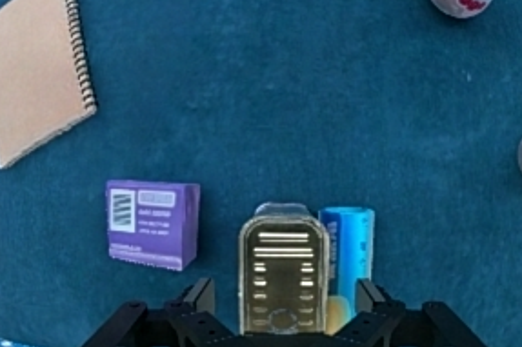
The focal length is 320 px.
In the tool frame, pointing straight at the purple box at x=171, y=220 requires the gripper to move up.
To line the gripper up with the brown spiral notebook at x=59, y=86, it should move 9.1 inches to the left and 6.1 inches up.
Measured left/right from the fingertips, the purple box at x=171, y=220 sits 3.4 inches to the left.
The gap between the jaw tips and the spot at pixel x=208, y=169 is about 5.5 inches.
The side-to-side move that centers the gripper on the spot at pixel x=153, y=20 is 5.1 inches to the left.
